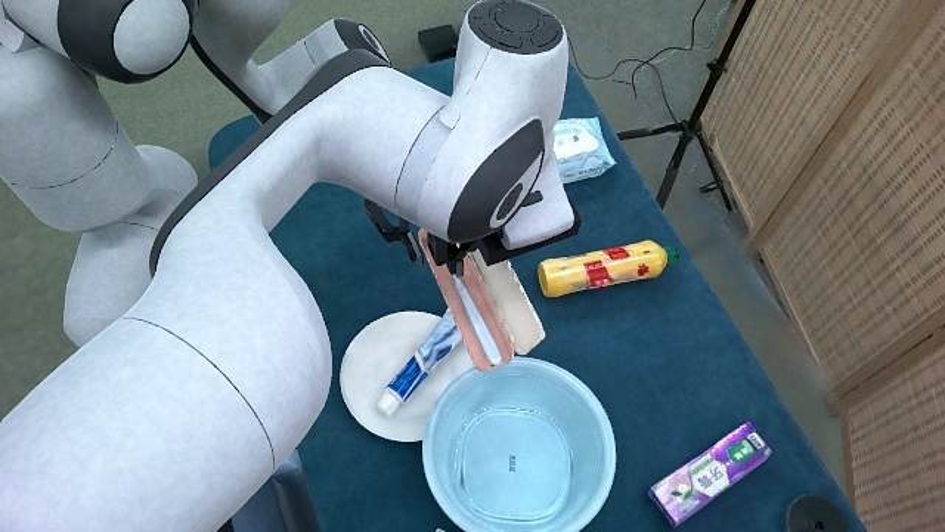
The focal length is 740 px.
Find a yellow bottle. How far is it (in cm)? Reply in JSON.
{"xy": [588, 277], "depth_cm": 116.9}
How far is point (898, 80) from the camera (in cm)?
149.1
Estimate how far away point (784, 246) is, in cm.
199.9
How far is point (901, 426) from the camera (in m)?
1.588
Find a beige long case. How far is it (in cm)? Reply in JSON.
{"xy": [523, 327], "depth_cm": 83.3}
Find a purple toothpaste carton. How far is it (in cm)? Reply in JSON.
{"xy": [719, 464], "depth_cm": 104.5}
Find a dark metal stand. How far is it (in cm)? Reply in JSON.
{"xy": [719, 62], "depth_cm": 177.9}
